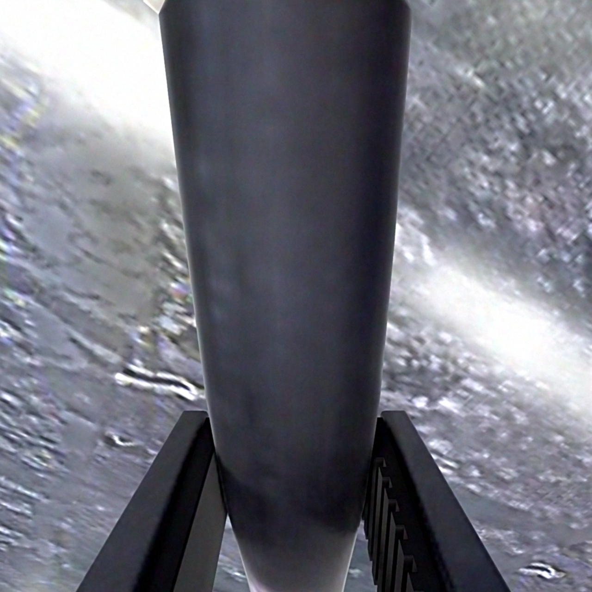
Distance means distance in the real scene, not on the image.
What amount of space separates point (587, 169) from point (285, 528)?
11.8 cm

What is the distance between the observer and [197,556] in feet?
0.179

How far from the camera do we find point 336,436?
55mm

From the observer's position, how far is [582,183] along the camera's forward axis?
0.116 m

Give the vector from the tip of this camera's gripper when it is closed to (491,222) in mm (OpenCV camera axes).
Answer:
(57, -52, 45)

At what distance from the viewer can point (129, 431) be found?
159mm

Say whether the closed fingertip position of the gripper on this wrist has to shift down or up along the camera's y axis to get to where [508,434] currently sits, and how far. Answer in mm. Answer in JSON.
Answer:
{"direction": "down", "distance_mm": 21}

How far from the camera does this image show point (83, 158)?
0.114 metres

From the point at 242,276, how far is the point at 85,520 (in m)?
0.191

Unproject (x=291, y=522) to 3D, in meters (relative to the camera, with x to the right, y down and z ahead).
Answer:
(-0.001, 0.033, 0.061)

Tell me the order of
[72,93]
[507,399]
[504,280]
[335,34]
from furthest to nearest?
[507,399], [504,280], [72,93], [335,34]

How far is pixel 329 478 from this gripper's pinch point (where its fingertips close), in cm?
1.9

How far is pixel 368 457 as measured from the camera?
0.065m

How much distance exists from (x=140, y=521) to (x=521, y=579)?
223 millimetres

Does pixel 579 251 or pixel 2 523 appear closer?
pixel 579 251

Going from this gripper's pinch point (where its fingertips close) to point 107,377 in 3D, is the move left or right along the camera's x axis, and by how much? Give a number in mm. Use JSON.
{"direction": "left", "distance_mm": 66}

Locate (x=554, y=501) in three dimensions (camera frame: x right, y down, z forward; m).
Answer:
(0.108, 0.085, 0.175)

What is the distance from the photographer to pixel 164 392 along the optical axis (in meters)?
0.150

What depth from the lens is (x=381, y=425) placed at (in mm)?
71

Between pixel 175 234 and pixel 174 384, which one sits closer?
pixel 175 234

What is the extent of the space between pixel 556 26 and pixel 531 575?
0.736ft

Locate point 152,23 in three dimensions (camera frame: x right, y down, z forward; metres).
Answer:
(-0.034, -0.065, 0.100)

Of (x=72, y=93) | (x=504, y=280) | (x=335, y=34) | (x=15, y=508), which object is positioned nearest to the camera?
(x=335, y=34)

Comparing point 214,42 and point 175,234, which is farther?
point 175,234

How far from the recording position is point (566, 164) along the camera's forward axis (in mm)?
114

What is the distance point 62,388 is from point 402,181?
0.134 meters

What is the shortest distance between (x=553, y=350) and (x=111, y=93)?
15.4 cm
